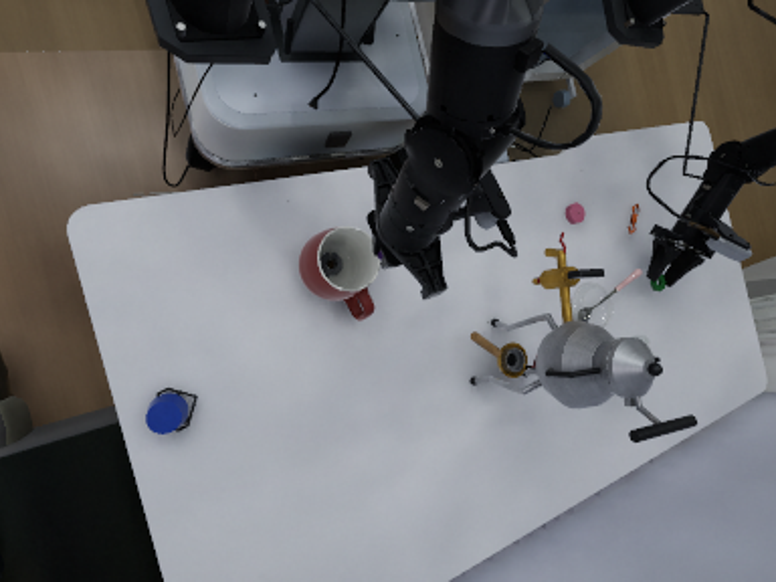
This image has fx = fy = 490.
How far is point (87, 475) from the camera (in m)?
0.86
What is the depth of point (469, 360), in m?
0.76
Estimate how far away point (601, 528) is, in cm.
76.6
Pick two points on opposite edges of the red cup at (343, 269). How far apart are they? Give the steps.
Actual size ≈ 9.7 cm
Edge pixels: (326, 299), (366, 232)
Size in pixels = sqrt((366 - 326)^2 + (299 - 232)^2) = 78 px
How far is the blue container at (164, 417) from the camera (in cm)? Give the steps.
Actual size ≈ 5.1 cm
Edge pixels: (163, 434), (176, 390)
Size in pixels = sqrt((176 - 163)^2 + (434 - 390)^2) = 46 px
Distance = focal length * actual size / size in pixels = 490 * 5.1 / 46 = 54.3 cm
